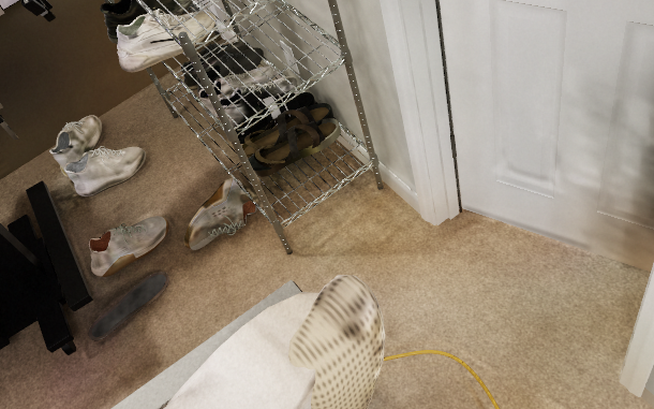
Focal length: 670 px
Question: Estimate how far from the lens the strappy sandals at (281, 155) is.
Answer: Somewhere near 2.16m.

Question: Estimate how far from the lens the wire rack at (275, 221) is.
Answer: Somewhere near 1.99m.

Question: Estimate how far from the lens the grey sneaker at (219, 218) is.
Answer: Somewhere near 2.18m.

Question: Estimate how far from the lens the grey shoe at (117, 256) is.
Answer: Somewhere near 2.21m.

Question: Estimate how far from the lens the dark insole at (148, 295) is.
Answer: Somewhere near 2.16m.

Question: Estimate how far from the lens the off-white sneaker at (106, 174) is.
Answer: Somewhere near 2.46m.

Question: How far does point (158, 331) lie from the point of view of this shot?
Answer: 2.08m from the camera.

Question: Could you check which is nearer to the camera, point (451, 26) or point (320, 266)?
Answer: Point (451, 26) is closer to the camera.

